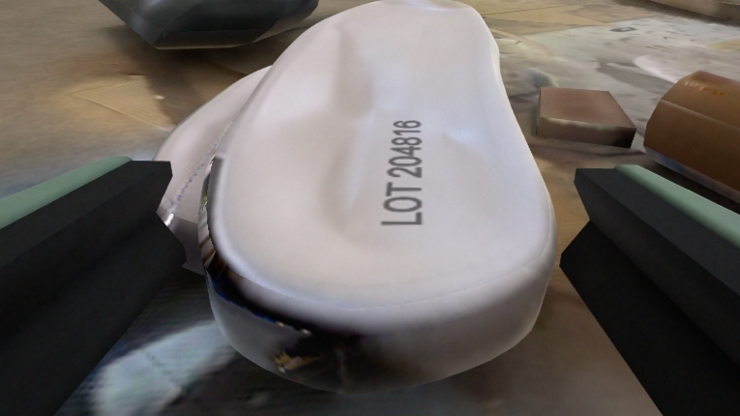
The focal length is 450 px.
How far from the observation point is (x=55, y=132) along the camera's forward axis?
0.226 m

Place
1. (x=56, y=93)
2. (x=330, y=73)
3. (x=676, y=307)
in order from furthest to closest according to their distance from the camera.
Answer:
(x=56, y=93), (x=330, y=73), (x=676, y=307)

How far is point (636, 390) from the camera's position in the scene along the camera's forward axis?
0.343ft

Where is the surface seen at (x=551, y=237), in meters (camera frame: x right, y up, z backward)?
(0.033, -0.005, -0.081)

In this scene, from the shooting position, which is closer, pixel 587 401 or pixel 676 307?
pixel 676 307

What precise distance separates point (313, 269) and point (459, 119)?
8.0cm

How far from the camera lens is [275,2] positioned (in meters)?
0.265

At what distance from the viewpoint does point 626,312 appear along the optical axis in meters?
0.068

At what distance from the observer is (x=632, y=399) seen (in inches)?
4.05

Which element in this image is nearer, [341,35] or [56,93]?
[341,35]

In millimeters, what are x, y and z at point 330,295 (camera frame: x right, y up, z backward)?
(-6, -13, -68)

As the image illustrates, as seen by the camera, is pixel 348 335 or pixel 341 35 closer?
pixel 348 335

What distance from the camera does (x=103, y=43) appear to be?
14.52 inches

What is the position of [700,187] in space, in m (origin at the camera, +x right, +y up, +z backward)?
(0.138, 0.009, -0.182)

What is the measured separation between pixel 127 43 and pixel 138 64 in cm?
6.7

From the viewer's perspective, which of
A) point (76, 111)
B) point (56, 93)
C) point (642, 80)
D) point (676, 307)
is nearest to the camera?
point (676, 307)

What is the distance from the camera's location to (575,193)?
17.8 cm

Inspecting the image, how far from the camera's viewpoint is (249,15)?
26.2 centimetres

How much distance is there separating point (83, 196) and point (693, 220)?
88 mm

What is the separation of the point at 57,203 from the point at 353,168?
0.062 m

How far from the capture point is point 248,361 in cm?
11.3

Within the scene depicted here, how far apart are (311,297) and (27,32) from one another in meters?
0.463

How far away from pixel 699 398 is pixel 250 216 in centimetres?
7.6
